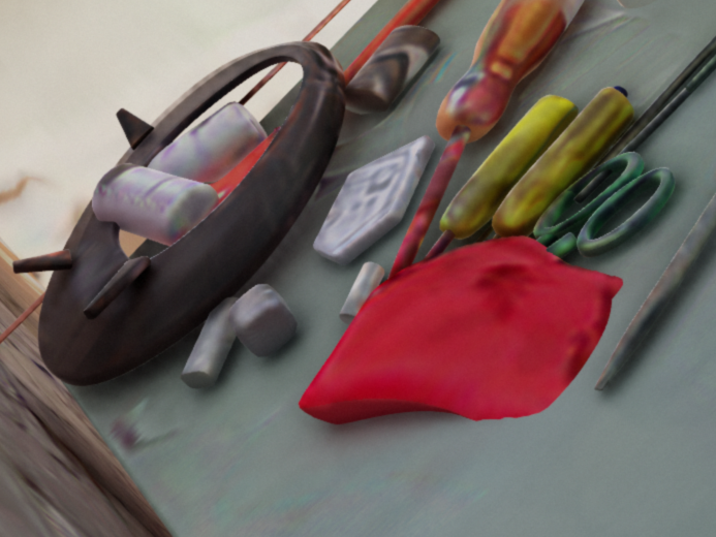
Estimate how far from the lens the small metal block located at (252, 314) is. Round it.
72 centimetres
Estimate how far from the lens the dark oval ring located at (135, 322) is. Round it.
79 centimetres
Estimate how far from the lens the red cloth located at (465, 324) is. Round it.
63 centimetres
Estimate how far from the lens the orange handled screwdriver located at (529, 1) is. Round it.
75 centimetres
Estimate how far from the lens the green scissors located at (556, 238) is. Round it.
65 centimetres
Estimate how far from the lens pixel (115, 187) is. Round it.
85 centimetres
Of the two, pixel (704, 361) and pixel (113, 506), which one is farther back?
pixel (113, 506)
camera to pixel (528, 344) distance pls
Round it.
62 centimetres
